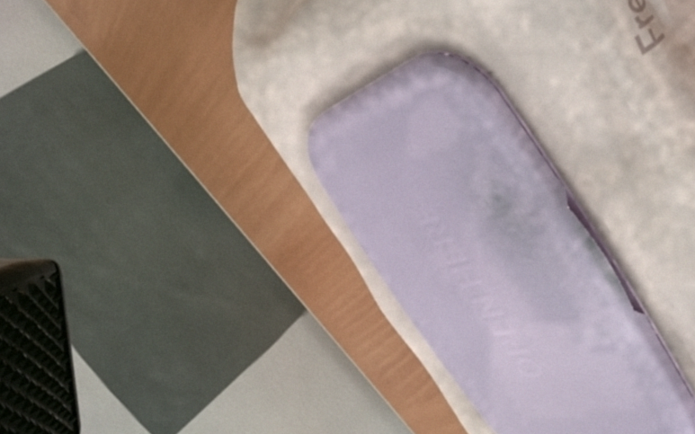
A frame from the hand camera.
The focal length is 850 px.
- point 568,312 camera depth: 18.2 cm
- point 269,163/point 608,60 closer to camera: Point 608,60
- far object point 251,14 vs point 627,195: Point 251,14
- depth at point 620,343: 17.8 cm
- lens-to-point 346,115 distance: 19.6 cm
